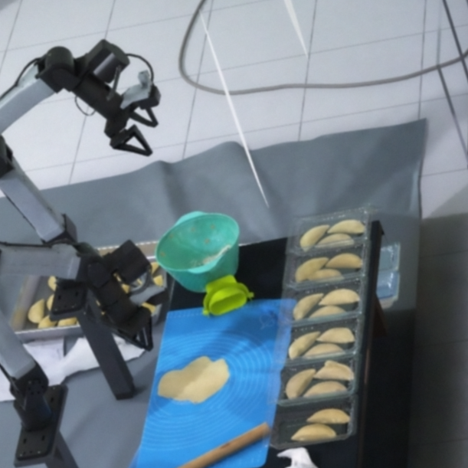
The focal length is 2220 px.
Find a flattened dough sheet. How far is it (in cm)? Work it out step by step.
Position in the image: (207, 373)
Edge pixels: (164, 396), (228, 367)
Span in the image = sqrt((228 - 164)**2 + (396 - 367)**2) = 70 px
True span ~ 14.6 cm
Distance = focal length * true span / span in the image = 2220 * 14.6 / 70 = 463.0 cm
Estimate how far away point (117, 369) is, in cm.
492.3
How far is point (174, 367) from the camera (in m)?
4.65
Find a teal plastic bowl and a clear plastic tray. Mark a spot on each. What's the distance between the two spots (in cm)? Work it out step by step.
Teal plastic bowl: pixel (188, 264), depth ~ 487.8 cm
Clear plastic tray: pixel (289, 381), depth ~ 445.6 cm
Offset across the image ~ 31.1 cm
Depth offset = 487.8 - 445.6 = 42.2 cm
Distance = sqrt(offset across the image**2 + depth offset**2) = sqrt(31.1**2 + 42.2**2) = 52.4 cm
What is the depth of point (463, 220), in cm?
511.1
